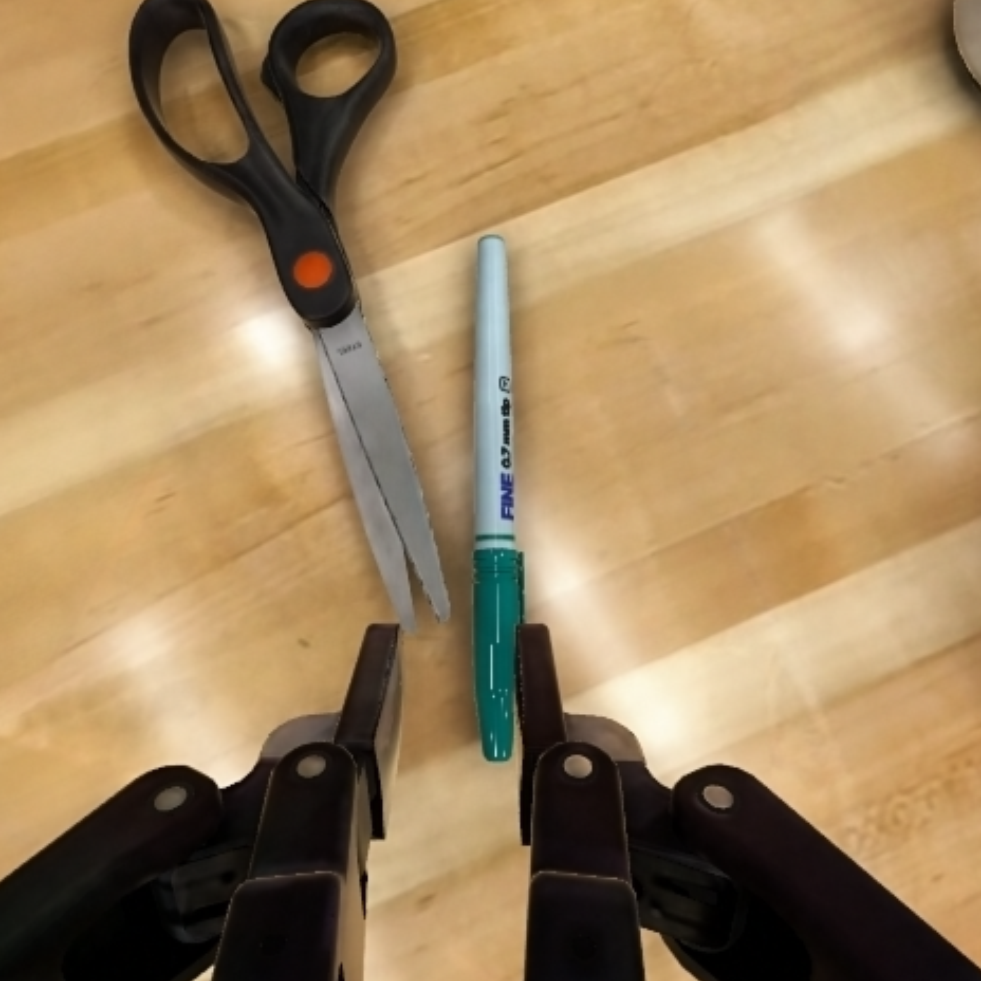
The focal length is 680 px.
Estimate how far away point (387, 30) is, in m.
0.196
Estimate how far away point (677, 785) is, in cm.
9.4
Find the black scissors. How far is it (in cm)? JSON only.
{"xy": [332, 282], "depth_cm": 18.1}
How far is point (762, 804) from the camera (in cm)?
9.0
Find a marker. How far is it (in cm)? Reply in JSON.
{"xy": [487, 392], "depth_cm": 18.0}
